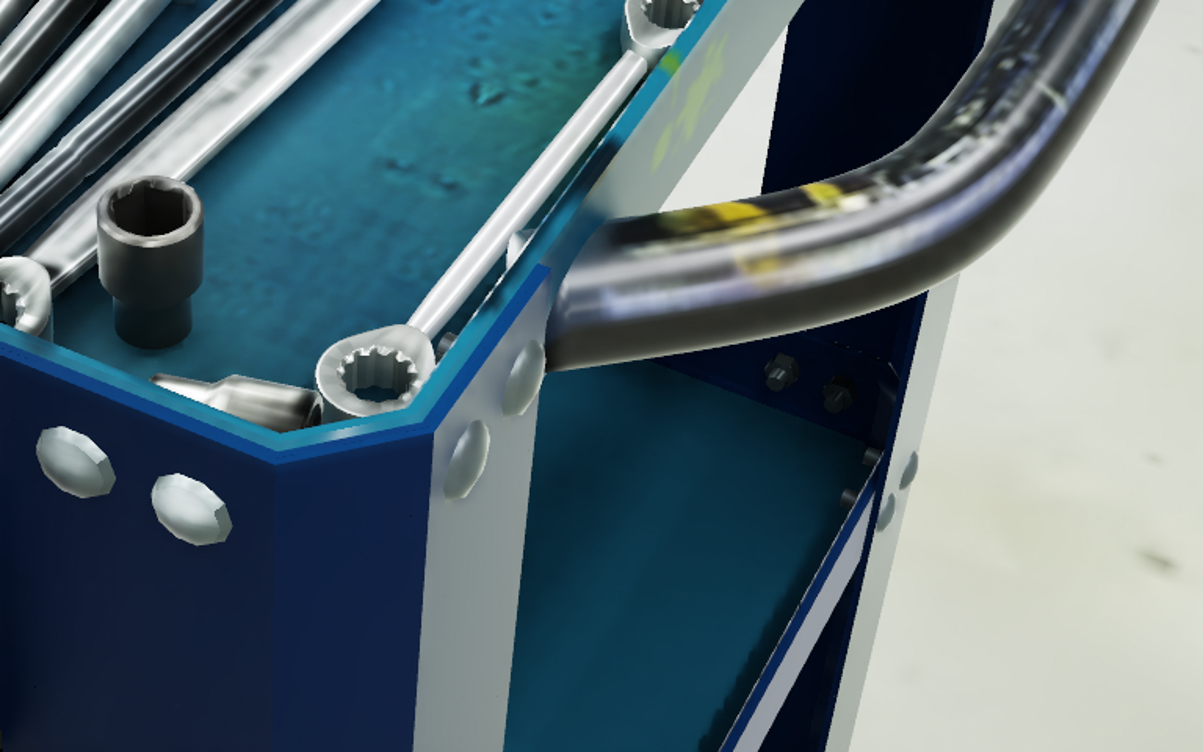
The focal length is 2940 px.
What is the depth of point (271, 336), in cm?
47.1
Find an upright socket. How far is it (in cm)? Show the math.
Location: (146, 209)
Endpoints: (150, 175), (150, 349)
Size in the image = 349 - 175 = 174 px
True size ~ 2.8 cm
Depth = focal length * true size / size in the image = 2940 * 2.8 / 174 = 47.3 cm
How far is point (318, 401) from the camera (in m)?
0.443
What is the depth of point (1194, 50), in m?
1.825
